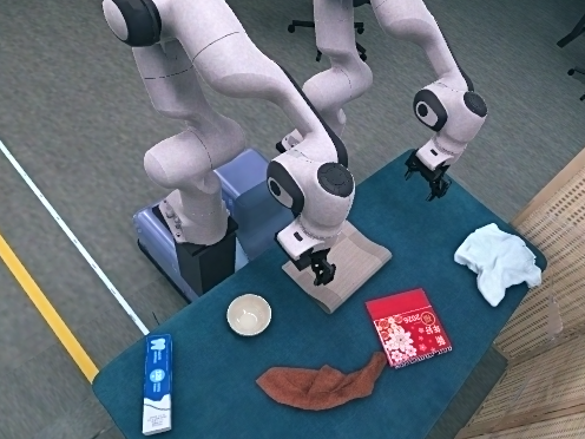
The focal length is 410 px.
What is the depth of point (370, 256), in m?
1.349
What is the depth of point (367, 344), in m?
1.222
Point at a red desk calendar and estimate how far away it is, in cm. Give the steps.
Location: (409, 339)
Edges: (396, 295), (420, 357)
Size in pixels = √((420 - 396)² + (357 - 295)²) = 66 px
Physical size ≈ 20.5 cm
Depth = focal length · physical size / size in pixels = 410 · 20.5 / 66 = 127.3 cm
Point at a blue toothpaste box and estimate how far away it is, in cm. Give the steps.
Location: (160, 362)
Edges: (156, 433), (158, 335)
Size in pixels = √((158 - 156)² + (433 - 335)²) = 98 px
Physical size ≈ 22.7 cm
Depth = focal length · physical size / size in pixels = 410 · 22.7 / 98 = 95.0 cm
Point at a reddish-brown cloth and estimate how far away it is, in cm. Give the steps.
Location: (297, 387)
Edges: (266, 393), (378, 376)
Size in pixels = √((378 - 266)² + (393 - 376)²) = 113 px
Physical size ≈ 31.1 cm
Depth = focal length · physical size / size in pixels = 410 · 31.1 / 113 = 112.8 cm
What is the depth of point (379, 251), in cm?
136.3
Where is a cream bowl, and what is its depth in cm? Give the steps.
Location: (256, 320)
Edges: (227, 315), (270, 315)
Size in pixels = 270 - 227 = 43 px
Physical size ≈ 11.7 cm
Depth = focal length · physical size / size in pixels = 410 · 11.7 / 43 = 111.6 cm
